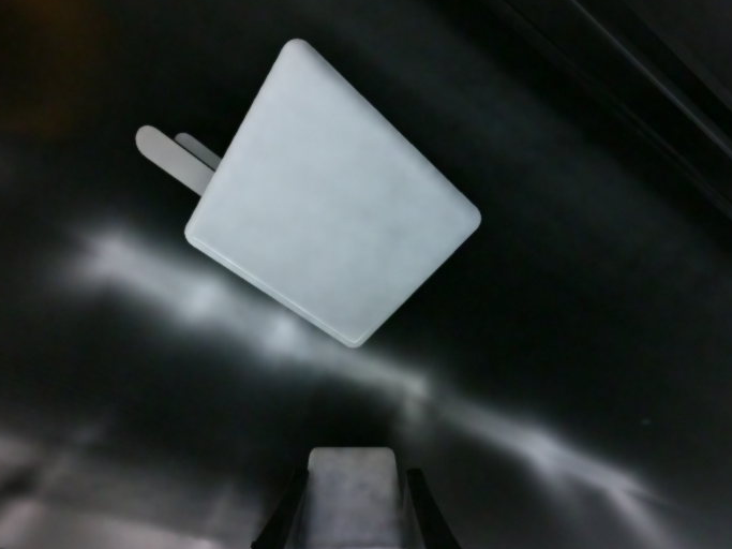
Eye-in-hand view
How far is the spot at (170, 416) from me, looking through this camera? Reply in plain English.
Approximately 106 mm.

Does the camera see the white cube at pixel (363, 546) at a greater distance than the white charger at pixel (362, 194)?
yep

Tell me how far it is between the white cube at pixel (363, 546) and the white charger at pixel (362, 194). Reply in plain English.
About 102 mm, straight-line.

What distance separates the spot at (273, 17) from the camera? Reply in plain English.
Roughly 63 mm from the viewpoint.

depth of the spot at (323, 146)
Reply in plain English.
It's roughly 52 mm from the lens.

distance from camera to the spot at (370, 342)? Reply in plain English.
Roughly 98 mm from the viewpoint.

So how far away from us is the spot at (439, 542) in this picture? Reply in plain English.
70 mm, roughly.

From where this photo was taken, how far away is the spot at (195, 395)? Reply in plain English.
The depth is 103 mm.

